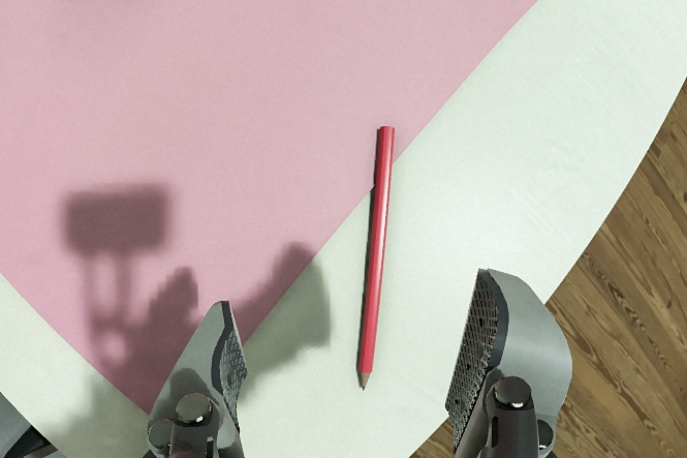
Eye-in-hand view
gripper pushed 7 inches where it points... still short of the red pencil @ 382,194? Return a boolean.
false
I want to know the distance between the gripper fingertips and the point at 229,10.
8.1 inches
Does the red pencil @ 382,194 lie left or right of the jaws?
right
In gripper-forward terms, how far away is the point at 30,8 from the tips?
7.4 inches
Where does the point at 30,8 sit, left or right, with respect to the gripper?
left
